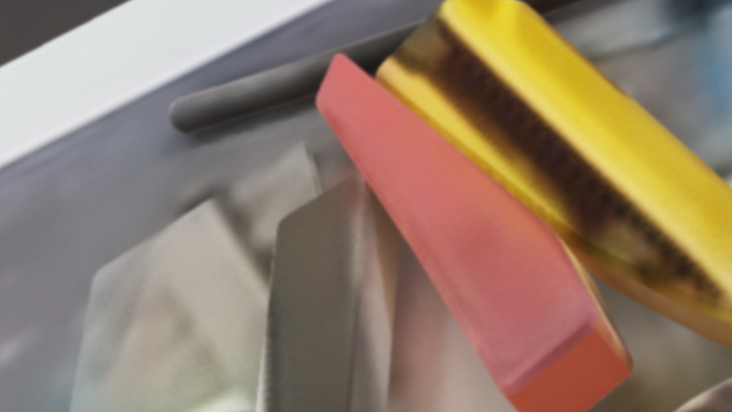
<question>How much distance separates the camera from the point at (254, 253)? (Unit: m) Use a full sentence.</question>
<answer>The estimated depth of the point at (254, 253) from the camera is 0.801 m.</answer>
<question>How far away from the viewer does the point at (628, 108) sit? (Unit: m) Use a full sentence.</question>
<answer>The point at (628, 108) lies at roughly 0.742 m from the camera.</answer>
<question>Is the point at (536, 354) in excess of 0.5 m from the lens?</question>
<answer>yes</answer>
